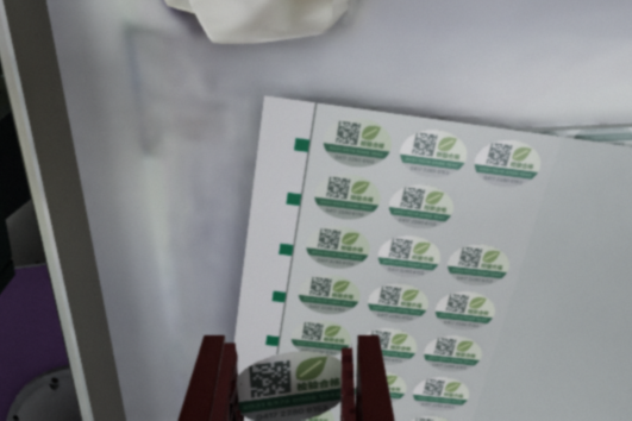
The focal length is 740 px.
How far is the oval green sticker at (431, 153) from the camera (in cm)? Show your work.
Real size ≈ 2.3 cm
Opposite edges: (400, 153), (466, 153)
Size in the image = 466 - 400 = 66 px
Depth = focal length · real size / size in the image = 740 · 2.3 / 66 = 25.8 cm
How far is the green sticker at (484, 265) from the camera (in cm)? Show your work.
Real size ≈ 2.3 cm
Opposite edges: (447, 265), (509, 265)
Size in the image = 509 - 447 = 62 px
Depth = focal length · real size / size in the image = 740 · 2.3 / 62 = 27.5 cm
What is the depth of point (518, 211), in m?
0.267
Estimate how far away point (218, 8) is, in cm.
22.2
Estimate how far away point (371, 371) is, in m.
0.127
